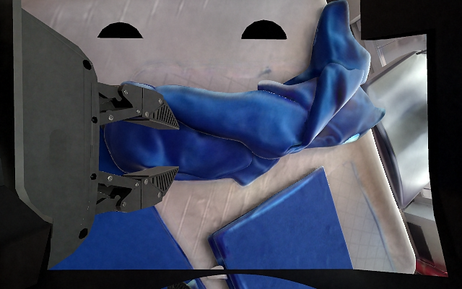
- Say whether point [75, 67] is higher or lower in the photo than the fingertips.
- Higher
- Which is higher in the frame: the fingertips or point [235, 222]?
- The fingertips
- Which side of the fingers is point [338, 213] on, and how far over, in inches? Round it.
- Right by 13in
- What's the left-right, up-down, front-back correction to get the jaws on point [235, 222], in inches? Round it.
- Right by 3in, down by 5in and forward by 4in
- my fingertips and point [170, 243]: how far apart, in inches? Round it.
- 7in
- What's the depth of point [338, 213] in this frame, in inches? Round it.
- 15in
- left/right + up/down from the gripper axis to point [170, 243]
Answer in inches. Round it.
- Left by 1in and down by 6in
